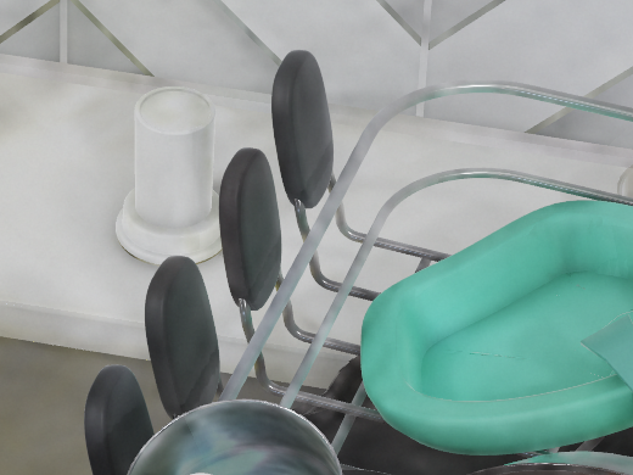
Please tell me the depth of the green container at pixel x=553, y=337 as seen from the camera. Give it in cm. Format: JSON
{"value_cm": 133}

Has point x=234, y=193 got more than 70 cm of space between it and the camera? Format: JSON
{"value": true}

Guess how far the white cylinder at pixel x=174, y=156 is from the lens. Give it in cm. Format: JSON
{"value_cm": 145}

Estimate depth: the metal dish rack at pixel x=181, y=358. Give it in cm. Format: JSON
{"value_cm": 126}

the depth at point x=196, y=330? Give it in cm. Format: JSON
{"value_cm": 127}

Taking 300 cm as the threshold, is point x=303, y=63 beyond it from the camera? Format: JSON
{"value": false}

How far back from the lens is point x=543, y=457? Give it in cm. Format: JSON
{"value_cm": 116}

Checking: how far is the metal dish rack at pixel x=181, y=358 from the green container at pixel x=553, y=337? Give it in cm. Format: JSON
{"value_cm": 15}

